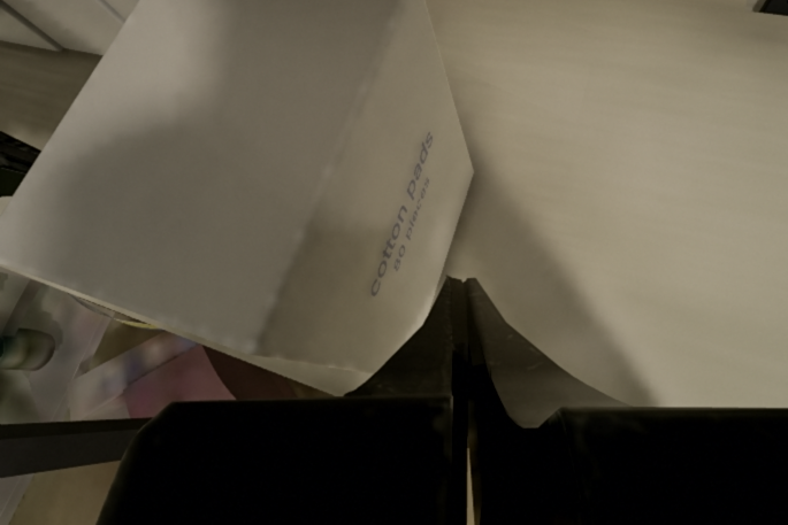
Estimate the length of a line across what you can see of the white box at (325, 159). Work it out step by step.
Real span ≈ 15.5 cm
Edge pixels: (92, 74), (461, 209)
Apparent span = √((461 - 92)² + (209 - 74)²) = 393 px
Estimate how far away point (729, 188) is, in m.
0.249
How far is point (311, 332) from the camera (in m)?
0.134
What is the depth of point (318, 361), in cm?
14.2
